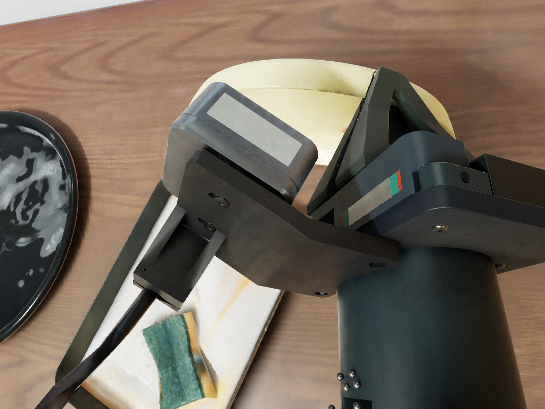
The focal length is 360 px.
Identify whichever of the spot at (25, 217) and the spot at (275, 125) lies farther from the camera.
spot at (25, 217)
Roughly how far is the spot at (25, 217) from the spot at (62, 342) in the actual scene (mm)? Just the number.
186
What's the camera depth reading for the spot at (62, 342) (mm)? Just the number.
437
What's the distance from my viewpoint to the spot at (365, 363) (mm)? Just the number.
111
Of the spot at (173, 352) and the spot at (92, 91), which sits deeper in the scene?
spot at (92, 91)
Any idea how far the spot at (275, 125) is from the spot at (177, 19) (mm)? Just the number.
518
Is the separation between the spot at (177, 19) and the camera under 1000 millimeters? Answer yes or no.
yes
